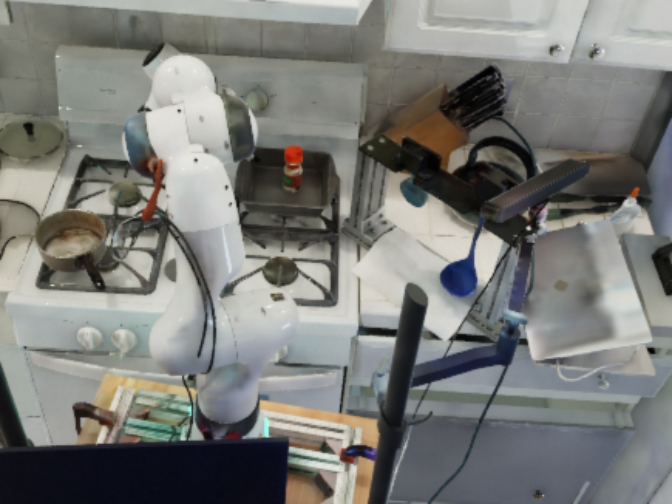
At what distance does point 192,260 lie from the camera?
4.272 ft

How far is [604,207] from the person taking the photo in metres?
2.115

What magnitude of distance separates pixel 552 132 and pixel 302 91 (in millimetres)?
693

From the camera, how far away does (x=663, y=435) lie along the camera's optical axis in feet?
6.738

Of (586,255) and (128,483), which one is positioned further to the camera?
(586,255)

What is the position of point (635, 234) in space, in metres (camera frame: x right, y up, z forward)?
(0.712, 0.042, 2.030)

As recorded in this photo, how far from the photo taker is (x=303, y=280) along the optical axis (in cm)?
194.0

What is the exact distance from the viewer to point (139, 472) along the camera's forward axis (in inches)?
43.79

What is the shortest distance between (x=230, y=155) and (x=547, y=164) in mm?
1132

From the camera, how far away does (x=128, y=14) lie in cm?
202.6

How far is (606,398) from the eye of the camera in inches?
82.15

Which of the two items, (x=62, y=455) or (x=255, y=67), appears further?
(x=255, y=67)

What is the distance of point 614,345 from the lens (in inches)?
67.47

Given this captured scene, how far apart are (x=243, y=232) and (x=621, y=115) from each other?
3.413 feet

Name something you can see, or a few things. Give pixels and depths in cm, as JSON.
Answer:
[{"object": "grey laptop", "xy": [564, 322], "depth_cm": 179.6}]

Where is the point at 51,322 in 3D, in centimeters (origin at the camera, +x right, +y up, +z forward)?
(-62.1, -15.3, 180.7)

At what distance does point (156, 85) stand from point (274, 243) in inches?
27.68

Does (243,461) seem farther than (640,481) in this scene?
No
